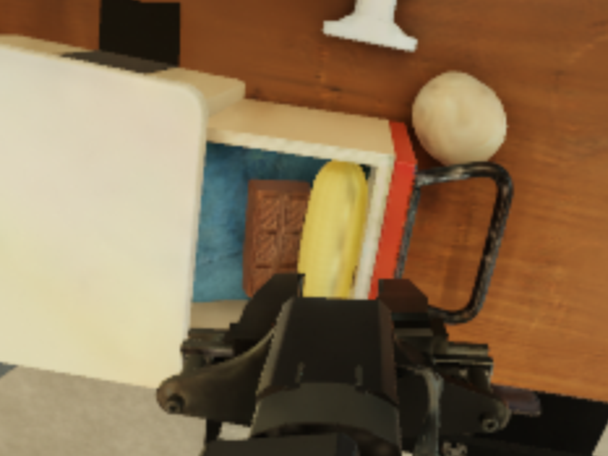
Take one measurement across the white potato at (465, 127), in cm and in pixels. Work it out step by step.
Real size ≈ 5.2 cm
Opposite edges: (424, 86), (492, 154)
Size in the image = √((492 − 424)² + (154 − 86)²) = 96 px
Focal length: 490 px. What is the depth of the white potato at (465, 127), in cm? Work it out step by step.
Depth = focal length × real size / size in the image = 490 × 5.2 / 96 = 26.5 cm
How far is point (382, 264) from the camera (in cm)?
22.3
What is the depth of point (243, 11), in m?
0.262
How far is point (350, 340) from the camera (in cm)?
11.1
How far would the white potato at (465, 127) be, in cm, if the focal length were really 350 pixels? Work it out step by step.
Depth = focal length × real size / size in the image = 350 × 5.2 / 96 = 19.0 cm
